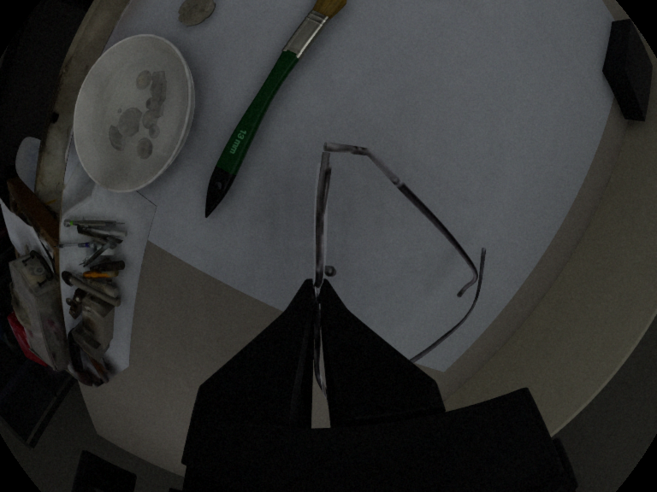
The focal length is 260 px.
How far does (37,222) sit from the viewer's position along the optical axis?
0.632ft

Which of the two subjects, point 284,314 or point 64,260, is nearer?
point 284,314

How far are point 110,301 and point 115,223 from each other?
0.254ft

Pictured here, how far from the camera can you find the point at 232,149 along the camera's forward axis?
0.465 feet

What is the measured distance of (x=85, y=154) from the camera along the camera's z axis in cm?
12.0

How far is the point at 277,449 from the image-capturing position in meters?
0.033

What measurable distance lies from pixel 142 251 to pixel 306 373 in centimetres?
16.8

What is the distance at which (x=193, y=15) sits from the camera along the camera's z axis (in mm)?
108

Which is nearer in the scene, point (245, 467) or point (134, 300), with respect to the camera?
point (245, 467)

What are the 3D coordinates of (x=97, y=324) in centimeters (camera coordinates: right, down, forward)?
(-22.2, 7.5, 17.3)

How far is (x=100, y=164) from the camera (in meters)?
0.131

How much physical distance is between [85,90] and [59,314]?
1.106 ft

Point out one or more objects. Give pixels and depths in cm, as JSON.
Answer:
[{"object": "white dish", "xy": [146, 72], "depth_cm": 11.4}, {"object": "metal eyeglasses", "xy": [322, 252], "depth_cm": 8.4}, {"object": "green-handled brush", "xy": [283, 66], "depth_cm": 12.4}]

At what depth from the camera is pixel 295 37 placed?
4.61 inches

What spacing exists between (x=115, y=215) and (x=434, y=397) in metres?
0.229

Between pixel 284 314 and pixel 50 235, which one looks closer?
pixel 284 314

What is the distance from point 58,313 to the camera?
22.6 centimetres

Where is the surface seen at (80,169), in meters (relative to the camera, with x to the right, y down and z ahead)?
(-0.202, -0.063, 0.138)
